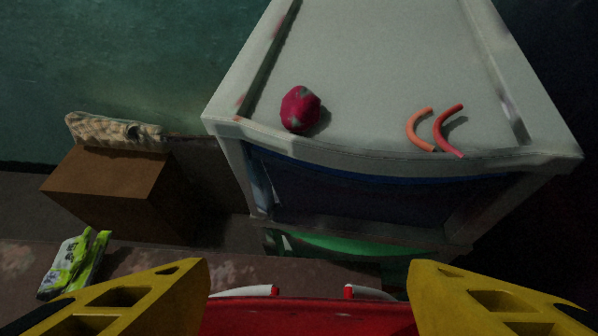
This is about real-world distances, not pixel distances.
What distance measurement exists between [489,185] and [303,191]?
0.553 ft

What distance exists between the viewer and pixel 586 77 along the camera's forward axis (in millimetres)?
296

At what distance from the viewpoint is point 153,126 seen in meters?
0.800

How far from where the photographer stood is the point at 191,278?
8.3 centimetres

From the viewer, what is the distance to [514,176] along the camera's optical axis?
0.208 meters

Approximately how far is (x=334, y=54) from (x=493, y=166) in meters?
0.184

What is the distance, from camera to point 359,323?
0.704 ft

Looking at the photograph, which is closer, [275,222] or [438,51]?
[438,51]

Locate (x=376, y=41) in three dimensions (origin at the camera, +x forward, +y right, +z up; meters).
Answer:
(0.305, 0.086, 0.140)

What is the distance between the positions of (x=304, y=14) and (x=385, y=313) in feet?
1.142

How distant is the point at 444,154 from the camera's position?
0.186m

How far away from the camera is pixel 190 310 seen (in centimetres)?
8.3

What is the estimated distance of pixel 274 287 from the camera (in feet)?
0.684

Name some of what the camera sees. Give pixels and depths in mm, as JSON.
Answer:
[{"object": "curved red cylinder", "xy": [436, 135], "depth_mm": 196}, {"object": "green packet", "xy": [67, 256], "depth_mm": 337}]

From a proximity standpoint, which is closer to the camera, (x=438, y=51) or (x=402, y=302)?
(x=402, y=302)

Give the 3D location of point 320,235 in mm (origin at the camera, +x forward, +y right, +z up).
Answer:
(353, 27, -87)

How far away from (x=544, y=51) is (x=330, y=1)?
287 millimetres

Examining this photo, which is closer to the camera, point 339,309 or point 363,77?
point 339,309
